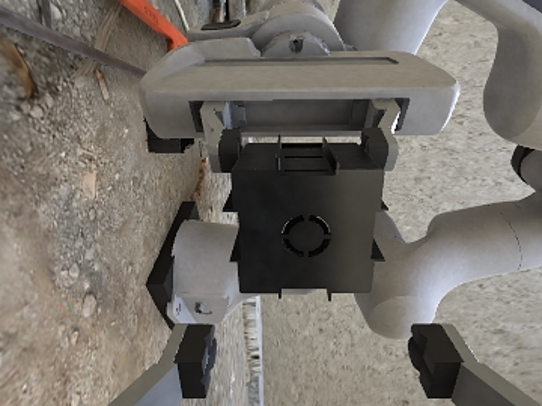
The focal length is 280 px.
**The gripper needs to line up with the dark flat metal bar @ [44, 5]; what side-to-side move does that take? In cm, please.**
Left 20.0 centimeters

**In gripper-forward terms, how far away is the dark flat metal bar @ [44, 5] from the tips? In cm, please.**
Approx. 16.4 centimeters

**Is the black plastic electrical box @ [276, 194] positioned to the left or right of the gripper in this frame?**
Left

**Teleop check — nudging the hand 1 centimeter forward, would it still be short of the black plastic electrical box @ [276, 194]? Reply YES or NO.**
YES

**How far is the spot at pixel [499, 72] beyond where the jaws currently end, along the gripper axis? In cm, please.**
Approx. 26.4 centimeters

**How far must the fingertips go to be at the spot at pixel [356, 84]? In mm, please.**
Approx. 132 millimeters

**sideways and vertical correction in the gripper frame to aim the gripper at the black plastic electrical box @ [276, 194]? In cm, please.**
Left 1.5 centimeters / up 5.1 centimeters

